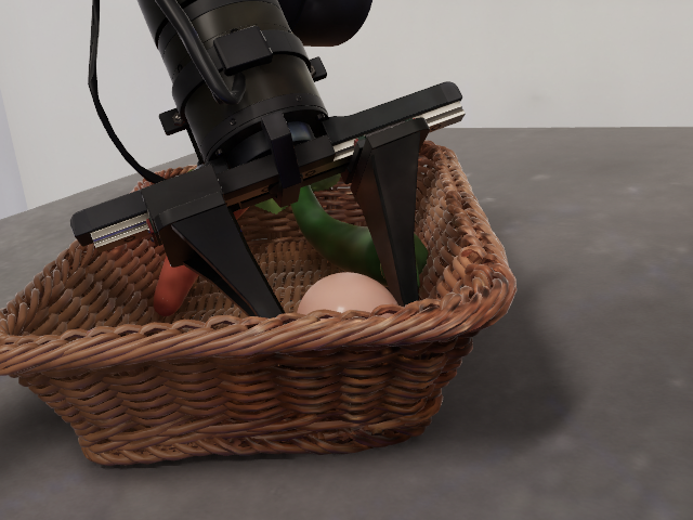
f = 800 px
The distance between the lens and the surface at (x=666, y=323) is 0.380 m.
The distance of the surface at (x=249, y=170) from the surface at (x=666, y=323) is about 0.208 m.
In this image, the depth of the surface at (x=249, y=170) is roughly 0.320 m.
